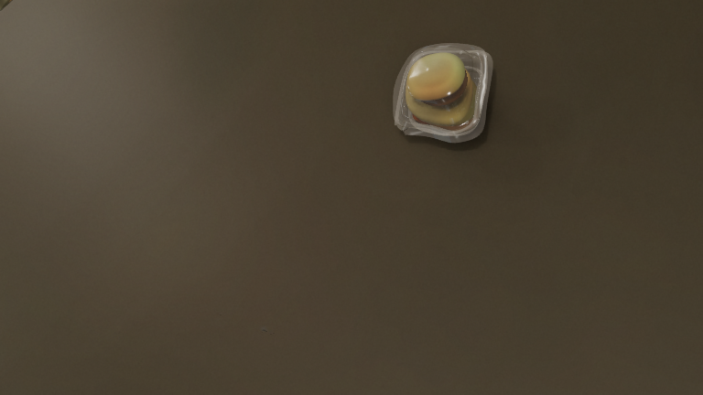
**Question:** Which has more distance from the camera: the spot at (350,357) or the spot at (281,140)?
**Answer:** spot at (281,140)

**Question:** From this vantage point, how far off is the spot at (348,229) (millimeters)? Leave out the unit.
**Answer:** 370

**Question:** Distance from camera to the spot at (141,229): does it exceed 600 millimeters?
**Answer:** no

**Question:** Verify: the spot at (594,165) has smaller depth from the camera than the spot at (132,147).
**Answer:** yes

**Question:** Give me the depth of the spot at (203,277). I need it in millimeters. Leave out the unit.
**Answer:** 379

